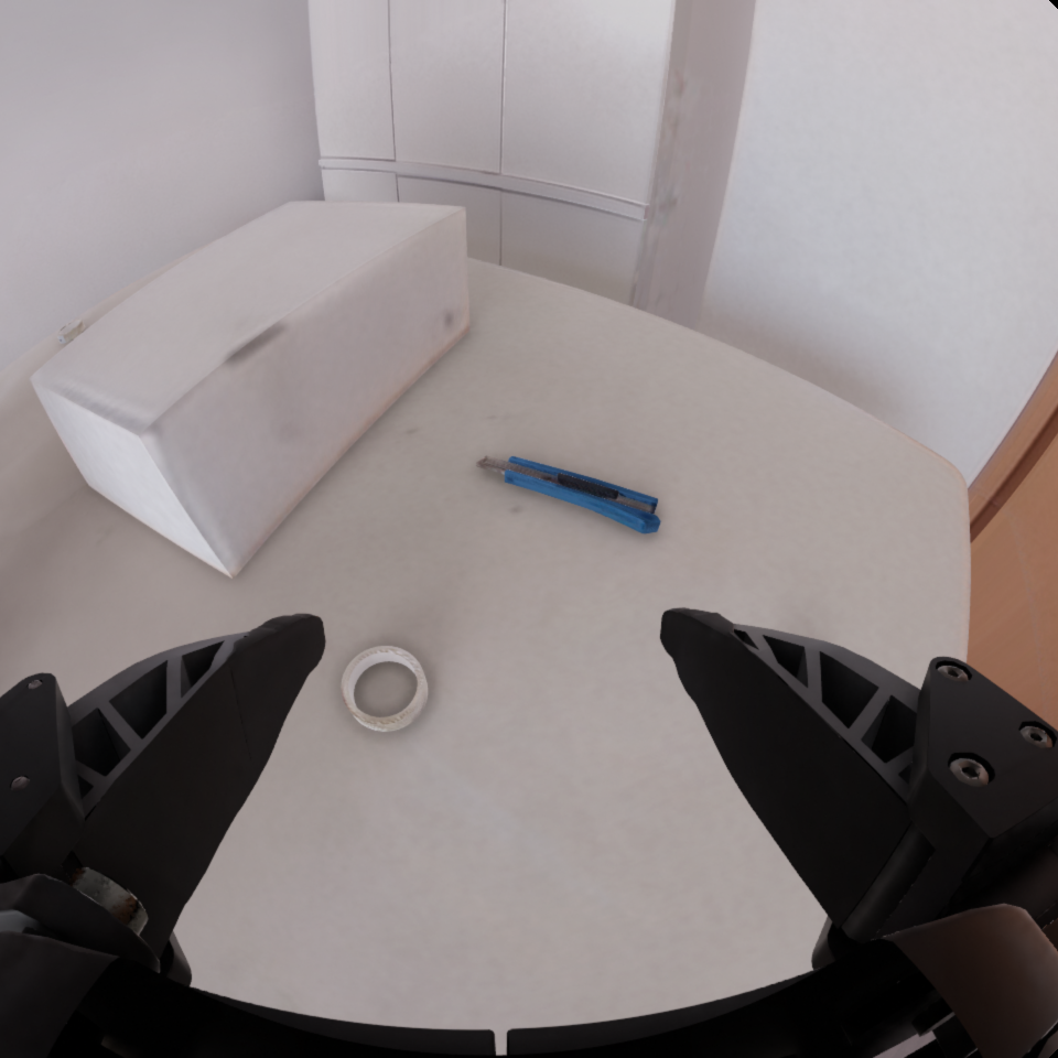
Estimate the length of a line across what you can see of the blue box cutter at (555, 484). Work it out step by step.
Physical size ≈ 13.1 cm
Endpoints: (480, 459), (660, 519)
Size in pixels = √((660 − 480)² + (519 − 459)²) = 190 px
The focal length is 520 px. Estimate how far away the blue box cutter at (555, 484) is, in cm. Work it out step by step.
Depth = focal length × physical size / size in pixels = 520 × 13.1 / 190 = 35.9 cm
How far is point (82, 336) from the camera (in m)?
0.308
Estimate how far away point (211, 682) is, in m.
0.069
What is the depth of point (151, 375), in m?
0.245
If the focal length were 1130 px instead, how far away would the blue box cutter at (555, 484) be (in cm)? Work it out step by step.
Depth = focal length × physical size / size in pixels = 1130 × 13.1 / 190 = 77.9 cm
